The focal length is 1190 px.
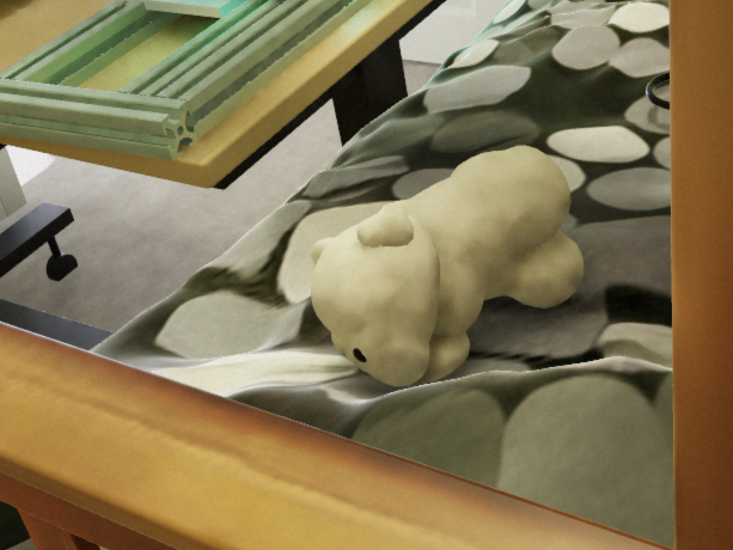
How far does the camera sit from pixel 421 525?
0.389 metres

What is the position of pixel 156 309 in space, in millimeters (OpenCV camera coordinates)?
(-137, 22, 770)

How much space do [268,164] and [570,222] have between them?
5.991ft

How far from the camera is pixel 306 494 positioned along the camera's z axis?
0.409 m

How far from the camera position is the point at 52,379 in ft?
1.592

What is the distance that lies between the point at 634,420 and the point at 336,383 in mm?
173

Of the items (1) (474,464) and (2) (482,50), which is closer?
(1) (474,464)

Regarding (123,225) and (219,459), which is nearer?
(219,459)

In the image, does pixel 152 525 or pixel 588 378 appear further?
pixel 588 378

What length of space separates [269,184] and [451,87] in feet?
4.936

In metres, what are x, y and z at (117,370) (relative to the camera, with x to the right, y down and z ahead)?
(-0.101, 0.039, 0.483)

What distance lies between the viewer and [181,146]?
101.0 centimetres

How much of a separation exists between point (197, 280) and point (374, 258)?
0.246m

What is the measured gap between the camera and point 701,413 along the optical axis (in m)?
0.261

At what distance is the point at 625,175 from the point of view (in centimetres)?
81.2

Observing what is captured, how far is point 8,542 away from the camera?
0.939 meters

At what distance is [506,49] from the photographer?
1.002m

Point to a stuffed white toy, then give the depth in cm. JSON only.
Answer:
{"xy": [499, 242], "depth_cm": 61.7}
